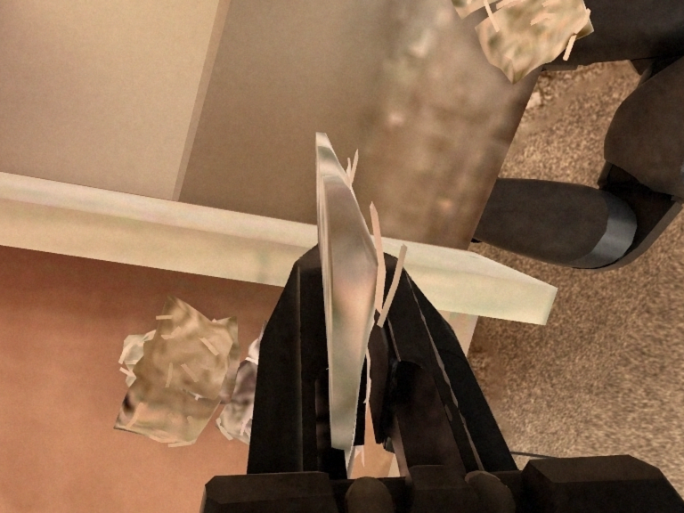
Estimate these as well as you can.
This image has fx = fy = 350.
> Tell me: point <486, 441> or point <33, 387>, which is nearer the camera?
Point <486, 441>.
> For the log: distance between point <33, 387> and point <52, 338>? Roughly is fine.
Approximately 4 centimetres.
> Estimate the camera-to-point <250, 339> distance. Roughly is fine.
Approximately 23 centimetres.
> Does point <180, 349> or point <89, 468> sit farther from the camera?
Point <89, 468>.
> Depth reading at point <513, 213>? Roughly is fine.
Approximately 43 centimetres.
